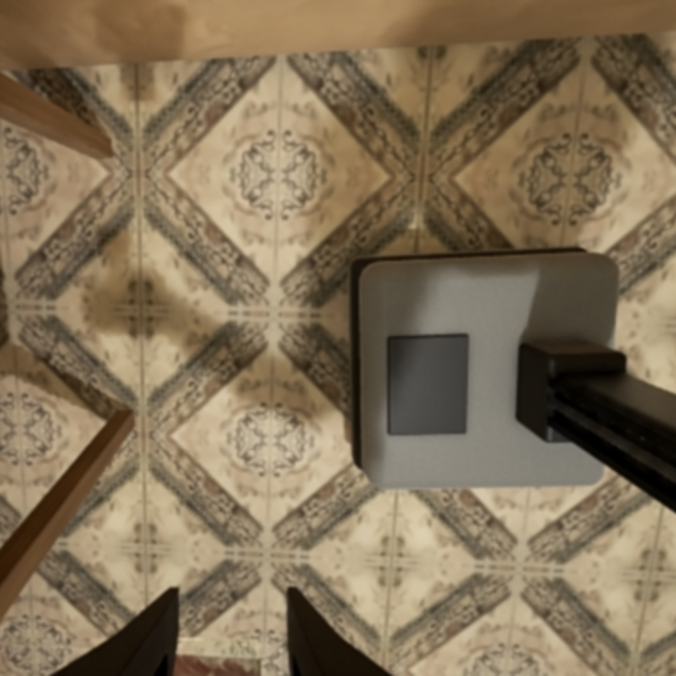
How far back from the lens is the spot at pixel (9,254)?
74.8cm.
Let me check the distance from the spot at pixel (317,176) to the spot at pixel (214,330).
43.9cm.
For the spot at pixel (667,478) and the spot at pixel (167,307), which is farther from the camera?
The spot at pixel (167,307).
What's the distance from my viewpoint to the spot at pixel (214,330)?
90.1cm.
